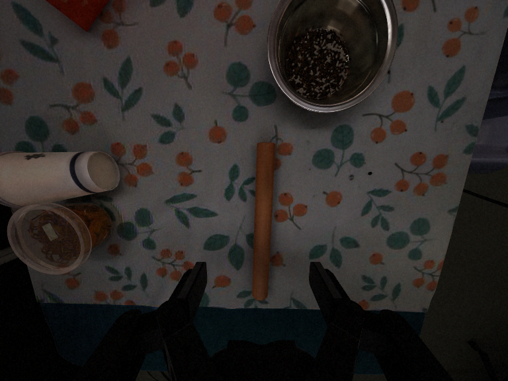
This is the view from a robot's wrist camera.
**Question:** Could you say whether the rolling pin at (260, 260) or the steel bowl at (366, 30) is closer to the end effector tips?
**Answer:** rolling pin

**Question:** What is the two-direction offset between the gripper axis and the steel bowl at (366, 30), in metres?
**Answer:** right 0.123 / up 0.230

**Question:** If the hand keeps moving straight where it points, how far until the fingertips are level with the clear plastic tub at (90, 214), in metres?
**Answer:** 0.091

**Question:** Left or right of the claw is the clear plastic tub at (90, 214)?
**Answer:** left

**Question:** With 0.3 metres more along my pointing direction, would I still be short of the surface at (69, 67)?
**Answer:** no

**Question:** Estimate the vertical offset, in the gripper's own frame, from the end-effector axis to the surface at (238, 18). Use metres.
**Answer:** up 0.259

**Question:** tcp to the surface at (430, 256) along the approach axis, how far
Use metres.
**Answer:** 0.116

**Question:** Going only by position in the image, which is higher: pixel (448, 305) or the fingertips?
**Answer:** the fingertips

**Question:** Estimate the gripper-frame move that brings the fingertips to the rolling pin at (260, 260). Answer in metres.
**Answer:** right 0.007 / down 0.059 / forward 0.092

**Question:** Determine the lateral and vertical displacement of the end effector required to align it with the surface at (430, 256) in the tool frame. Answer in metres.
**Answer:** right 0.286 / down 0.068

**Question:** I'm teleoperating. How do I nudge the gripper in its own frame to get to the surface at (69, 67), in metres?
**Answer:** left 0.249 / up 0.207 / forward 0.124

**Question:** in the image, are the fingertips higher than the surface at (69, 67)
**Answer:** no

